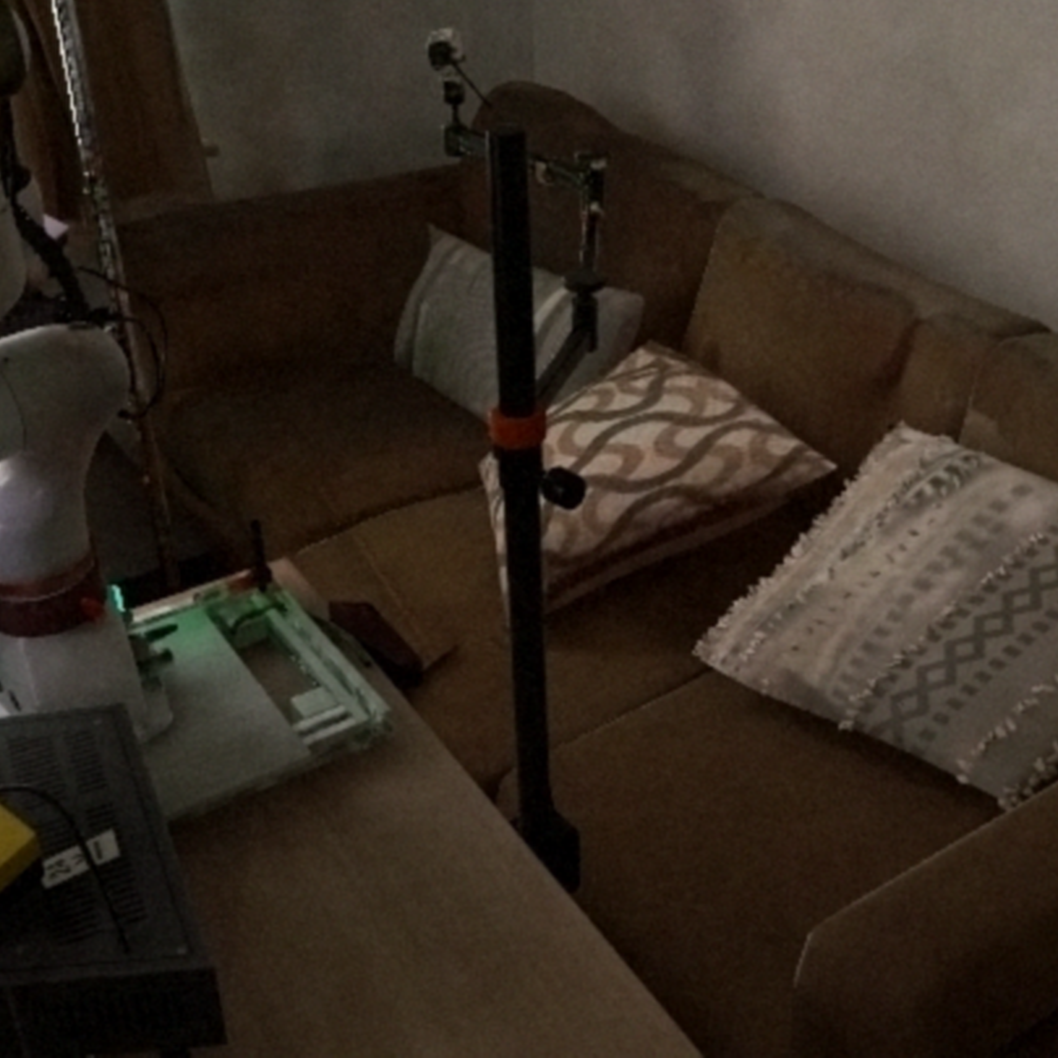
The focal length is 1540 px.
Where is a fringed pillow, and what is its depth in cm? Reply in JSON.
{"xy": [949, 664], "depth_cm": 196.8}
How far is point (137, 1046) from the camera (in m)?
1.226
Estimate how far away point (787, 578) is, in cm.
214.4
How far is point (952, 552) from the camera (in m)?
2.050
